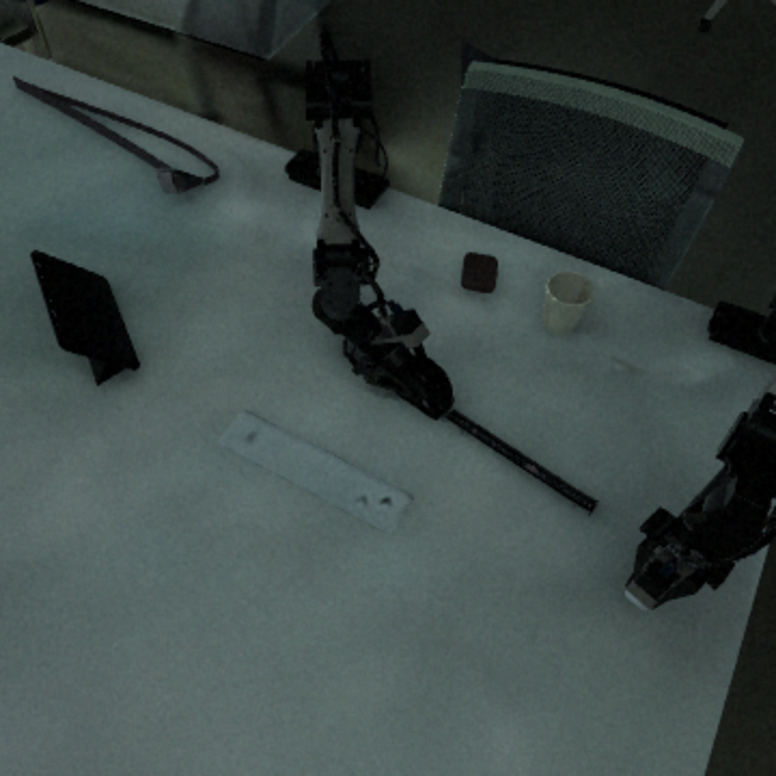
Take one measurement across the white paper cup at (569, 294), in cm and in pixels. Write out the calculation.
Real span ≈ 9.6 cm
Opposite edges: (569, 271), (569, 331)
Span in pixels = 331 - 271 = 60 px
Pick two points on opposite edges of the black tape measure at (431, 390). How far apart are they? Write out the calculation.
Real span ≈ 9.6 cm
Opposite edges: (401, 366), (451, 407)
Span in pixels = √((451 - 401)² + (407 - 366)²) = 65 px
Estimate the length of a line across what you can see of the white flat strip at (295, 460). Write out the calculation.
Real span ≈ 29.2 cm
Opposite edges: (230, 426), (402, 516)
Span in pixels = √((402 - 230)² + (516 - 426)²) = 194 px
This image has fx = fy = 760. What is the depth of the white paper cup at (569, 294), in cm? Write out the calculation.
Distance = focal length · real span / span in pixels = 760 · 9.6 / 60 = 121.6 cm
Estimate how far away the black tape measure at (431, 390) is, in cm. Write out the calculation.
Distance = focal length · real span / span in pixels = 760 · 9.6 / 65 = 112.2 cm
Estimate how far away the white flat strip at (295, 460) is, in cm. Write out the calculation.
Distance = focal length · real span / span in pixels = 760 · 29.2 / 194 = 114.4 cm
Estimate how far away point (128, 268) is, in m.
1.36
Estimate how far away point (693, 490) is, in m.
1.07
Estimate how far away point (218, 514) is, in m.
1.07
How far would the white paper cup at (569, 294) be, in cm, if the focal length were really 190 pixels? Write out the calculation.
Distance = focal length · real span / span in pixels = 190 · 9.6 / 60 = 30.4 cm
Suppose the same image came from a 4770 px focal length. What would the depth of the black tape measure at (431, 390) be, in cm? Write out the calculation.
Distance = focal length · real span / span in pixels = 4770 · 9.6 / 65 = 704.5 cm
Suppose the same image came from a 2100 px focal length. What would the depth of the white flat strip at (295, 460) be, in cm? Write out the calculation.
Distance = focal length · real span / span in pixels = 2100 · 29.2 / 194 = 316.1 cm
